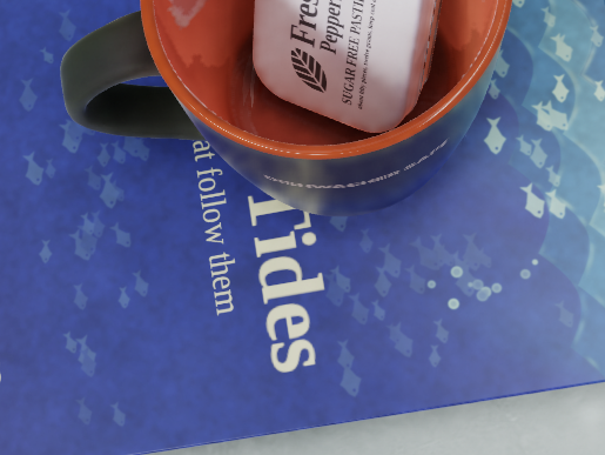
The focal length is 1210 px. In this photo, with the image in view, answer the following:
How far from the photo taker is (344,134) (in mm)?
357

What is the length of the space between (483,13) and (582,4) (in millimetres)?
75

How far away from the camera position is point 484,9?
0.308 metres

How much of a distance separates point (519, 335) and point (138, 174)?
124 mm

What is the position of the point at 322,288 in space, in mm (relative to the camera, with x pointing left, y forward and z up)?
(-6, 357, -18)

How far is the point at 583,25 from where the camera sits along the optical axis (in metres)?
0.370

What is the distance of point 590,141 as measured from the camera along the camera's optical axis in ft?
1.186

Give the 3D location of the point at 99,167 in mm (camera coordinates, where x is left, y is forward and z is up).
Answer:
(63, 373, 19)

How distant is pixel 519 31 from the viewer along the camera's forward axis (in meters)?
0.372

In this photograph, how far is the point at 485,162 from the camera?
0.363m

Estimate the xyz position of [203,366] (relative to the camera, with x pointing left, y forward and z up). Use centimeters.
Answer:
(2.9, 35.4, -4.1)

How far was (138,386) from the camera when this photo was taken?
1.162 feet

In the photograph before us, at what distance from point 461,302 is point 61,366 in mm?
120

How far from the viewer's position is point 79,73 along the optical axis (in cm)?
30.8

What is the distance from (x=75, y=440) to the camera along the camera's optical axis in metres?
0.352
